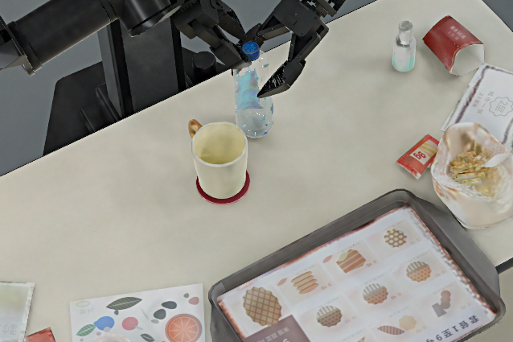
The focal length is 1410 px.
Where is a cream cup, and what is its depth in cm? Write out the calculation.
Location: (215, 171)
Edge pixels: (217, 122), (217, 197)
Apparent size = 197 - 122 = 75 px
True size: about 12.8 cm
Depth = focal length * true size / apparent size = 1410 * 12.8 / 75 = 240.6 cm
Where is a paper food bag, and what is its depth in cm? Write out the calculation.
Location: (490, 212)
Edge pixels: (471, 122), (471, 229)
Apparent size = 229 - 122 = 107 px
True size: about 18.5 cm
Depth = focal length * true size / apparent size = 1410 * 18.5 / 107 = 243.8 cm
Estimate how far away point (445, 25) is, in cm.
256.6
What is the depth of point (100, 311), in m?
2.267
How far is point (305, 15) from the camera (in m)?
2.351
